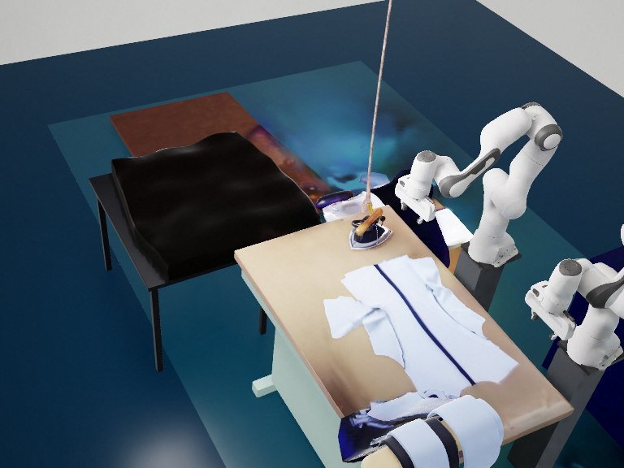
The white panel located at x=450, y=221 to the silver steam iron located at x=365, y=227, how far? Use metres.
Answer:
0.78 m
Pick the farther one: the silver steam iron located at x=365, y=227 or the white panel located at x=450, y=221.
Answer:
the white panel
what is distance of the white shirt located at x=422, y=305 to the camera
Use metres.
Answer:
3.00 m
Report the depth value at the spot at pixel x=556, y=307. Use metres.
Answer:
2.41 m
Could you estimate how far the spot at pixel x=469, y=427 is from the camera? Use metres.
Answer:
2.15 m
